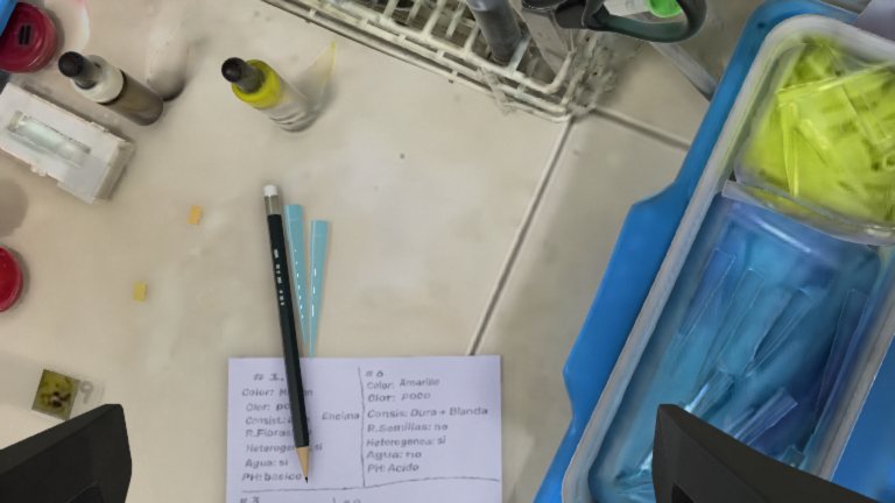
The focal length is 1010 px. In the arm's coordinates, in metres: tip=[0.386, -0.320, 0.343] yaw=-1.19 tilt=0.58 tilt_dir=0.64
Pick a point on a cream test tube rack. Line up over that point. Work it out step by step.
Cream test tube rack: pixel (491, 68)
Where the gripper would land: (541, 394)
Offset right in the picture ≈ -0.012 m
Offset up in the picture ≈ 0.139 m
Picture right, in the arm's axes = (cos(yaw), sin(yaw)) = (cos(-1.19), sin(-1.19)) = (0.372, -0.928)
Picture up, in the arm's axes = (-sin(yaw), cos(yaw)) = (0.928, 0.372)
Move = offset right * picture right + offset up * picture up = -0.012 * (0.372, -0.928) + 0.139 * (0.928, 0.372) = (0.125, 0.063) m
New position = tip + move = (0.386, -0.320) + (0.125, 0.063) = (0.511, -0.257) m
Distance to move = sqrt(0.125^2 + 0.063^2) = 0.140 m
Lined up before moving (within 0.02 m)? 0.140 >= 0.02, so no
